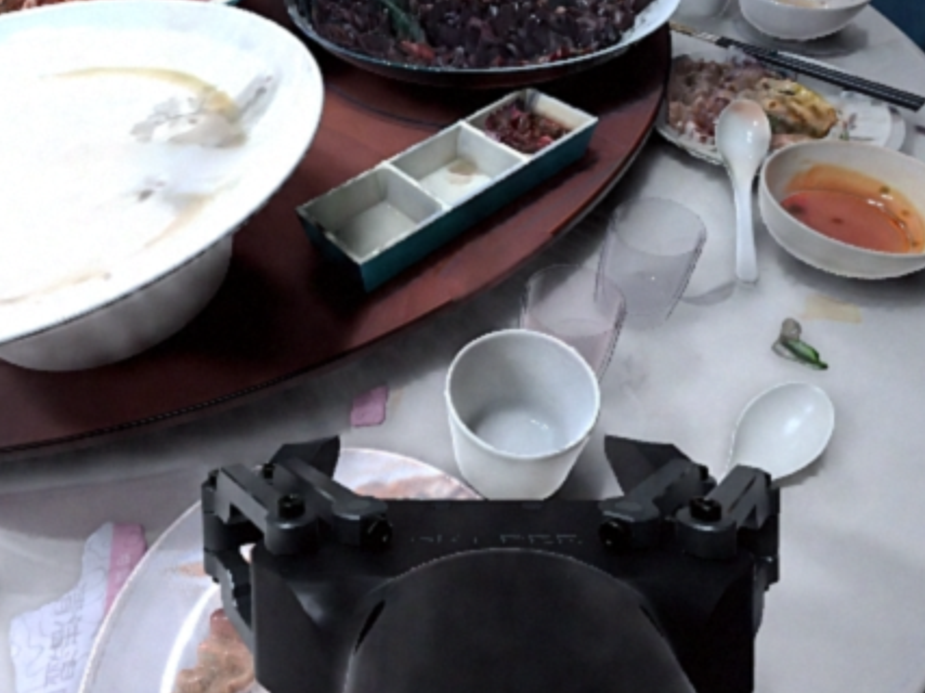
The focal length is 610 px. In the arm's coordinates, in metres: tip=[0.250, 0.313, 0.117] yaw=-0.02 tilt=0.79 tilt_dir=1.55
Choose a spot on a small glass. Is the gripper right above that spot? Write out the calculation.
Small glass: at (631, 250)
Spot straight below the gripper: (461, 535)
Gap right in the picture: about 0.101 m
Gap up in the picture: about 0.142 m
Picture right, in the arm's axes = (cos(yaw), sin(yaw)) = (cos(-0.02), sin(-0.02)) = (1.000, -0.020)
Picture up, in the arm's axes = (-sin(yaw), cos(yaw)) = (0.020, 1.000)
Move = gap right * picture right + gap up * picture up = 0.101 * (1.000, -0.020) + 0.142 * (0.020, 1.000) = (0.104, 0.140) m
Target = tip + move = (0.250, 0.313) + (0.104, 0.140) = (0.354, 0.453) m
Distance to move = sqrt(0.104^2 + 0.140^2) = 0.174 m
Lined up (within 0.02 m)? 0.174 >= 0.02, so no
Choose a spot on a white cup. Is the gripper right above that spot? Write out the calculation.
White cup: at (523, 440)
Spot straight below the gripper: (461, 535)
Gap right in the picture: about 0.036 m
Gap up in the picture: about 0.055 m
Picture right, in the arm's axes = (cos(yaw), sin(yaw)) = (cos(-0.02), sin(-0.02)) = (1.000, -0.020)
Picture up, in the arm's axes = (-sin(yaw), cos(yaw)) = (0.020, 1.000)
Move = gap right * picture right + gap up * picture up = 0.036 * (1.000, -0.020) + 0.055 * (0.020, 1.000) = (0.037, 0.054) m
Target = tip + move = (0.250, 0.313) + (0.037, 0.054) = (0.287, 0.367) m
Distance to move = sqrt(0.037^2 + 0.054^2) = 0.065 m
Lined up (within 0.02 m)? 0.065 >= 0.02, so no
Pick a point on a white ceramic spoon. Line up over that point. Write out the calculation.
White ceramic spoon: at (770, 434)
Spot straight below the gripper: (461, 535)
Gap right in the picture: about 0.171 m
Gap up in the picture: about 0.059 m
Picture right, in the arm's axes = (cos(yaw), sin(yaw)) = (cos(-0.02), sin(-0.02)) = (1.000, -0.020)
Picture up, in the arm's axes = (-sin(yaw), cos(yaw)) = (0.020, 1.000)
Move = gap right * picture right + gap up * picture up = 0.171 * (1.000, -0.020) + 0.059 * (0.020, 1.000) = (0.172, 0.056) m
Target = tip + move = (0.250, 0.313) + (0.172, 0.056) = (0.422, 0.369) m
Distance to move = sqrt(0.172^2 + 0.056^2) = 0.181 m
Lined up already (within 0.02 m)? 0.181 >= 0.02, so no
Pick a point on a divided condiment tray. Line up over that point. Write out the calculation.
Divided condiment tray: at (462, 163)
Spot straight below the gripper: (461, 535)
Gap right in the picture: about 0.008 m
Gap up in the picture: about 0.250 m
Picture right, in the arm's axes = (cos(yaw), sin(yaw)) = (cos(-0.02), sin(-0.02)) = (1.000, -0.020)
Picture up, in the arm's axes = (-sin(yaw), cos(yaw)) = (0.020, 1.000)
Move = gap right * picture right + gap up * picture up = 0.008 * (1.000, -0.020) + 0.250 * (0.020, 1.000) = (0.013, 0.250) m
Target = tip + move = (0.250, 0.313) + (0.013, 0.250) = (0.263, 0.563) m
Distance to move = sqrt(0.013^2 + 0.250^2) = 0.250 m
Lined up already (within 0.02 m)? 0.250 >= 0.02, so no
